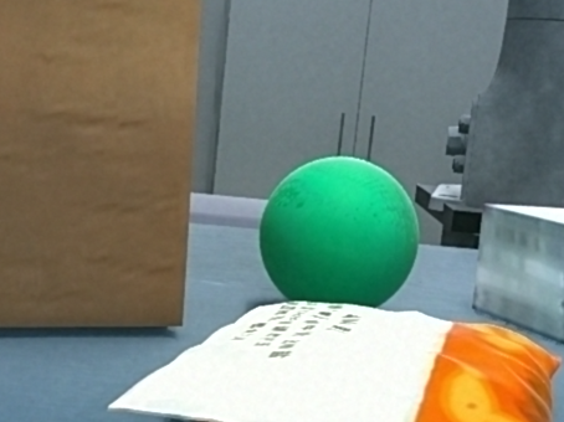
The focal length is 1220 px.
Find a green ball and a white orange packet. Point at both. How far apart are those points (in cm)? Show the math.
Green ball: at (331, 228), depth ≈ 45.1 cm
White orange packet: at (377, 368), depth ≈ 29.7 cm
Difference in the image plane ≈ 4.8 cm
Depth difference = 45.1 - 29.7 = 15.4 cm
Total distance = √(difference in the image plane² + depth difference²) = √(4.8² + 15.4²) = 16.1 cm
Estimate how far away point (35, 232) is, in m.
0.393
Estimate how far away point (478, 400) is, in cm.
28.8
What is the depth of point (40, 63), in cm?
37.7
